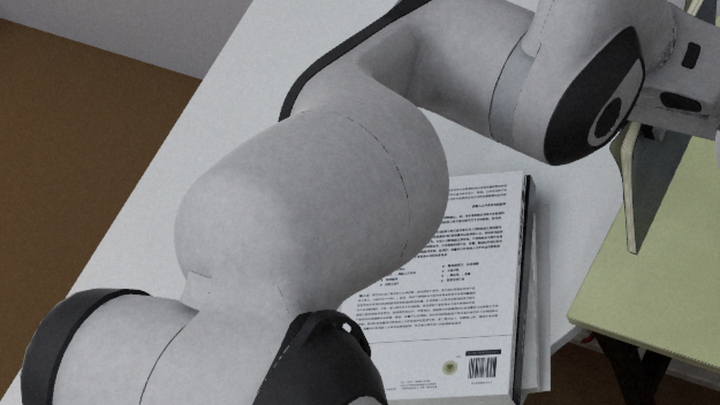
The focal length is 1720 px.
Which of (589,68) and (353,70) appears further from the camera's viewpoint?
(589,68)

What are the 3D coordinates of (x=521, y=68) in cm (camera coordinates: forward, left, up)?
(117.4, -11.1, 9.2)

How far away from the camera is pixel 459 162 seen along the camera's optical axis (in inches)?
74.77

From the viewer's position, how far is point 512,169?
187.0 centimetres

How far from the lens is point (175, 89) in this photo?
10.129ft

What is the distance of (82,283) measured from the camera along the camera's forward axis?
6.505ft

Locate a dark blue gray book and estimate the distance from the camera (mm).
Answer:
[636,154], 1404 mm

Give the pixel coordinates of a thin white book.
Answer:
(537, 377)

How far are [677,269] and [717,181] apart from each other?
0.11 metres

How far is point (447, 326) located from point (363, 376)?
0.83 metres

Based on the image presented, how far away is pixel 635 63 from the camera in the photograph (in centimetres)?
118.9

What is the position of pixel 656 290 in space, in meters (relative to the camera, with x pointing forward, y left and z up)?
(1.715, -0.297, -0.089)

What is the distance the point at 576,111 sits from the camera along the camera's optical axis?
1165 millimetres

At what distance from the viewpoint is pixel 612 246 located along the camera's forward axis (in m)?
1.76

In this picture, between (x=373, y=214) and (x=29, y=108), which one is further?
(x=29, y=108)

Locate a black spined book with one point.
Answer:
(524, 270)

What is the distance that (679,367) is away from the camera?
7.956ft

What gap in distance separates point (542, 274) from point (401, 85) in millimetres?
631

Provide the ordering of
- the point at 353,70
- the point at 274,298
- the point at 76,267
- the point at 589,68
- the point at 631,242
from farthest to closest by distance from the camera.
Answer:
the point at 76,267, the point at 631,242, the point at 589,68, the point at 353,70, the point at 274,298

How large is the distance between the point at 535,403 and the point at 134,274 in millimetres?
777
